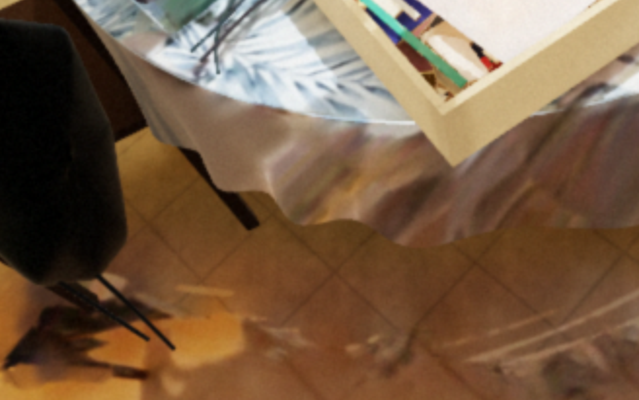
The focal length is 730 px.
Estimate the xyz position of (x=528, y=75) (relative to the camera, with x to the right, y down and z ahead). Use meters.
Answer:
(0.175, -0.104, 0.593)

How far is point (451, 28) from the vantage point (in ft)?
2.192

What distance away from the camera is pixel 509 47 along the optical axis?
0.602 m

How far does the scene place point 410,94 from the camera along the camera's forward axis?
0.629m

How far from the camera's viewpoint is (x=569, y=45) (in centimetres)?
59.2

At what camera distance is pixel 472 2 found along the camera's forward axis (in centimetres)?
63.6

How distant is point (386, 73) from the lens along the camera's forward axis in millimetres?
663

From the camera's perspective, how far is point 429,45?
2.168ft

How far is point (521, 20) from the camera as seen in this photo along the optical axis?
1.997 feet

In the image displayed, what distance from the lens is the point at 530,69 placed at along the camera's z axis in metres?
0.588
